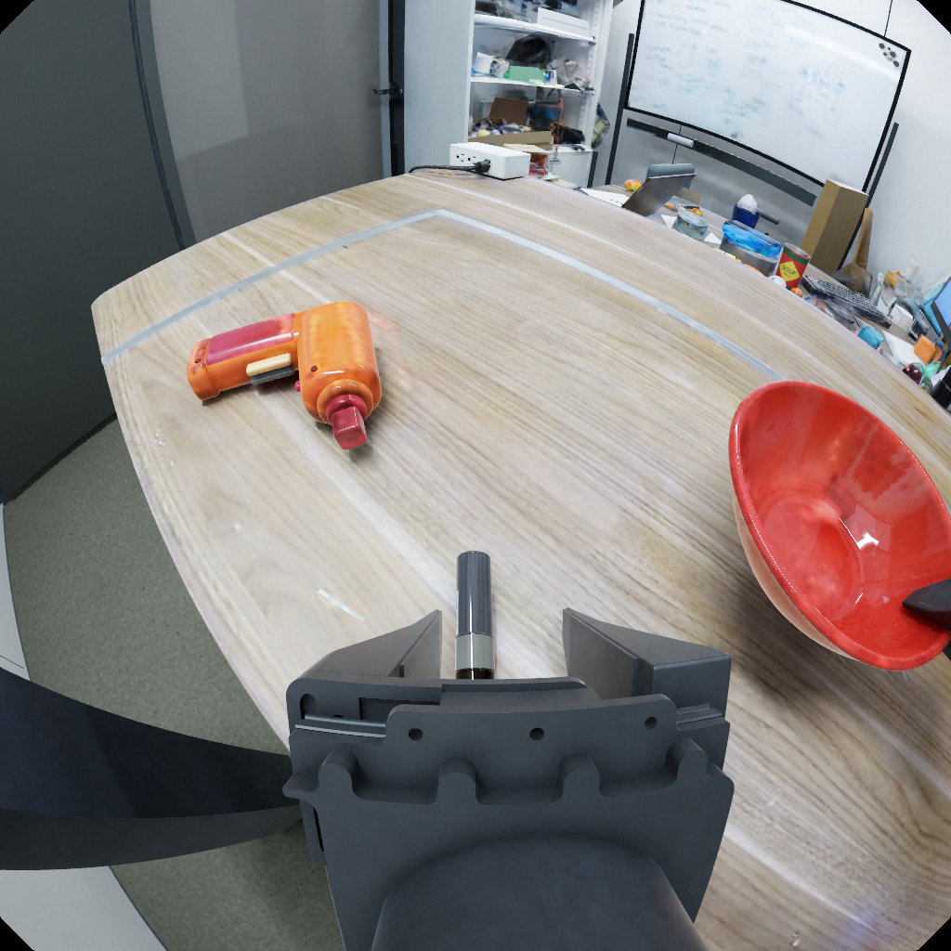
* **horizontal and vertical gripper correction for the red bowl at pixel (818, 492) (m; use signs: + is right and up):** [+0.20, +0.05]
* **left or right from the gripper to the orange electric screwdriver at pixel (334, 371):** left
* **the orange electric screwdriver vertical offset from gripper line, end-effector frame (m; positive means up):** +0.13
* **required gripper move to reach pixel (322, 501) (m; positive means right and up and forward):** [-0.10, +0.05, +0.08]
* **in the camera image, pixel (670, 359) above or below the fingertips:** above
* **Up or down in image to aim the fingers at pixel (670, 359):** up
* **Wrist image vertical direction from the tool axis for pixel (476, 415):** up
